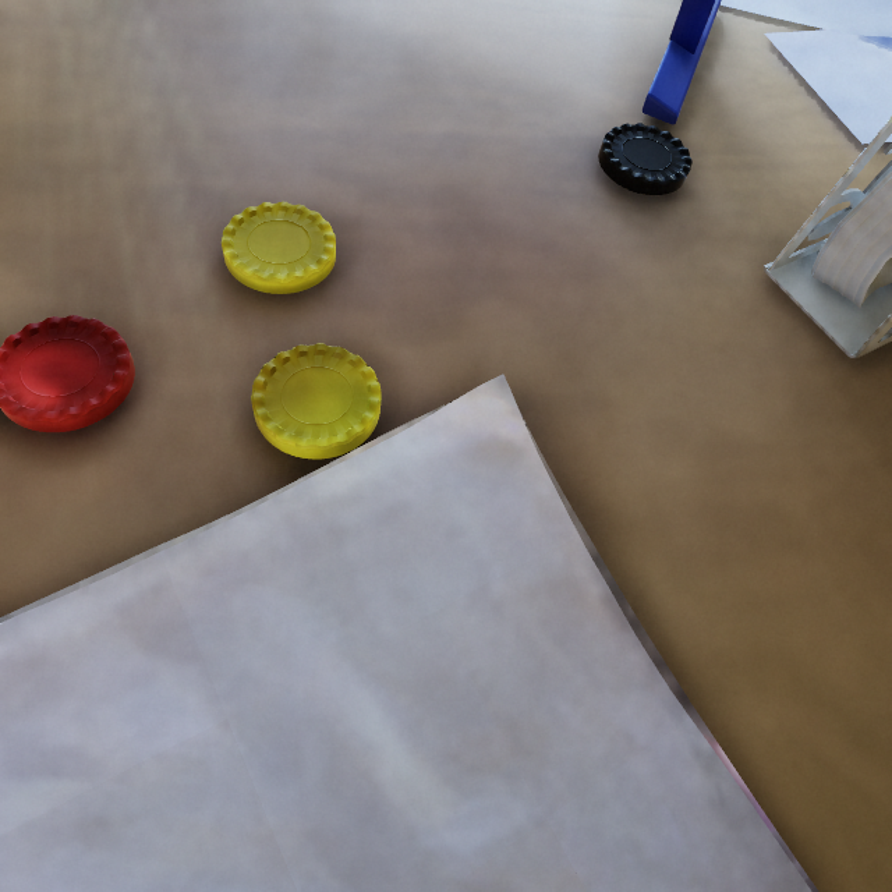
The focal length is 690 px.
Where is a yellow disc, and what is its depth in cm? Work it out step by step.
Position in the image: (300, 417)
Edges: (250, 400), (380, 400)
Size in the image = 380 - 250 = 130 px
Physical size ≈ 3.1 cm
Distance from the camera = focal length * physical size / size in the image = 690 * 3.1 / 130 = 16.5 cm
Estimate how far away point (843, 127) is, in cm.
26.9
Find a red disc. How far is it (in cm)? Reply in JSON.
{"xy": [41, 364], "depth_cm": 16.4}
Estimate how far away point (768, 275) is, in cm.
21.7
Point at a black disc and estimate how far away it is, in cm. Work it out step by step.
Position in the image: (622, 154)
Edges: (602, 142), (686, 176)
Size in the image = sqrt((686 - 602)^2 + (176 - 142)^2) = 91 px
Physical size ≈ 3.0 cm
Distance from the camera = focal length * physical size / size in the image = 690 * 3.0 / 91 = 22.7 cm
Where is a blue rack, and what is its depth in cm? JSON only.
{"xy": [666, 109], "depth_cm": 25.0}
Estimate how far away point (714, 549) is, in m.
0.167
